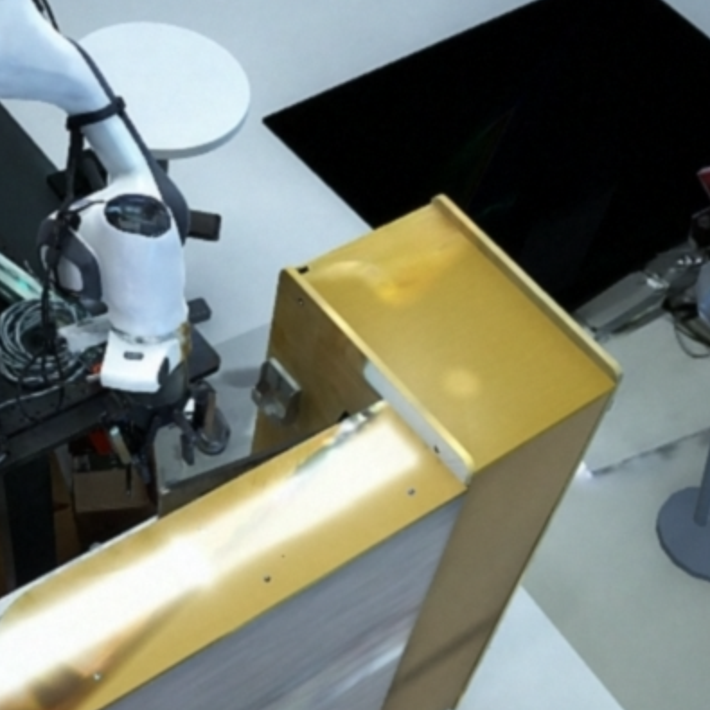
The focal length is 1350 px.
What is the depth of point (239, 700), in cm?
172.0
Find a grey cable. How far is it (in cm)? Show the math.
Location: (35, 320)
Opposite edges: (5, 375), (24, 300)
Size in the image = √((24 − 5)² + (375 − 300)²) = 77 px
Actual size ≈ 12.0 cm
Depth = focal length × actual size ÷ size in the image = 1350 × 12.0 ÷ 77 = 210.4 cm
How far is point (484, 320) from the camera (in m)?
1.807
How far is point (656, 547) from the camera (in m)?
2.925
